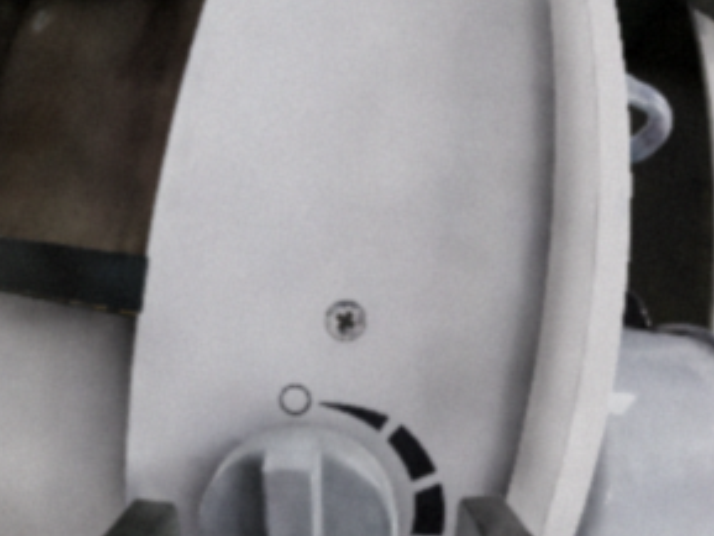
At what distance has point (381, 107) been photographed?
97 mm

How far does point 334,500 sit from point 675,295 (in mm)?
329

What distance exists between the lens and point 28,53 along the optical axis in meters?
0.36

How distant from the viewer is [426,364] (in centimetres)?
9.4

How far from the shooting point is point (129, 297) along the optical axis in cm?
9.0

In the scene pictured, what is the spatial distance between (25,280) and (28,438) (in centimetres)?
4.4

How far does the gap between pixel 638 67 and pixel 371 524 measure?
0.45 m

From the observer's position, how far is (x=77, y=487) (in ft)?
0.31

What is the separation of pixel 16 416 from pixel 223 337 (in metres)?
0.07

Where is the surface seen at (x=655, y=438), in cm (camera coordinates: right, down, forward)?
(7.9, 4.3, 9.7)

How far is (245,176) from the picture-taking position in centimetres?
9.4

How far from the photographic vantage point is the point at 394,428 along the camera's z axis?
0.09 metres

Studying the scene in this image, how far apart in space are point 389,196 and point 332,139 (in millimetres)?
17

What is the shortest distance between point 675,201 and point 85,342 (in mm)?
388

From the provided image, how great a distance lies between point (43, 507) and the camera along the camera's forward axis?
9.2cm

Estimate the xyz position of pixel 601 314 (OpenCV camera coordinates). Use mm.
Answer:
(49, 9, 82)

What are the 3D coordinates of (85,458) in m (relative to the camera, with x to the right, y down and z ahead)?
(-0.068, 0.048, 0.094)

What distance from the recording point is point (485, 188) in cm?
9.7
